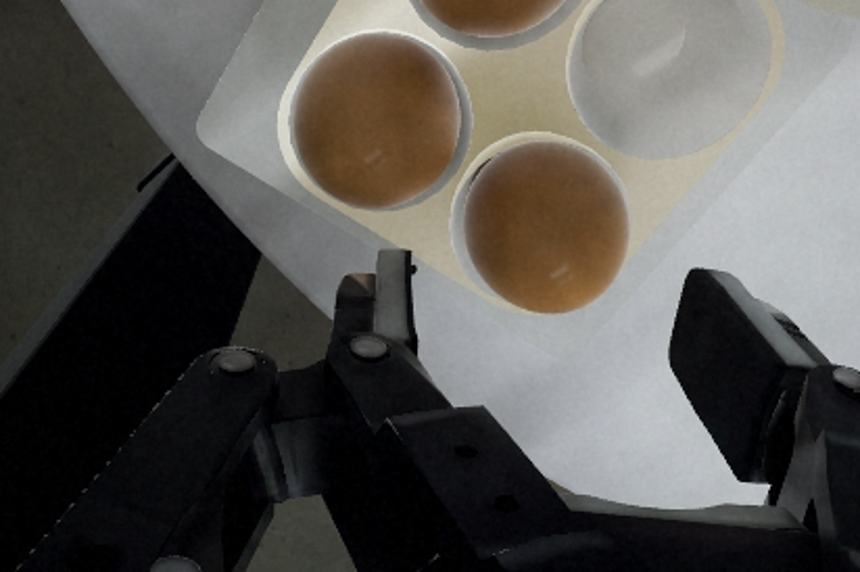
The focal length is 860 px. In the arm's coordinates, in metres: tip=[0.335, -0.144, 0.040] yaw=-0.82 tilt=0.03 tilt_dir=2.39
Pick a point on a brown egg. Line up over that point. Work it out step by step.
Brown egg: pixel (543, 209)
Where the gripper would land: (514, 223)
Gap right in the image ~ 0.006 m
Gap up in the image ~ 0.004 m
Image right, in the arm's axes = (cos(yaw), sin(yaw)) = (cos(-0.82), sin(-0.82)) = (0.682, -0.731)
Image up, in the arm's axes = (-sin(yaw), cos(yaw)) = (0.731, 0.682)
Move = gap right * image right + gap up * image up = 0.006 * (0.682, -0.731) + 0.004 * (0.731, 0.682) = (0.007, -0.002) m
New position = tip + move = (0.335, -0.144) + (0.007, -0.002) = (0.342, -0.146) m
Length of the move = sqrt(0.007**2 + (-0.002)**2) = 0.007 m
Already lined up (within 0.02 m)? 0.007 < 0.02, so yes
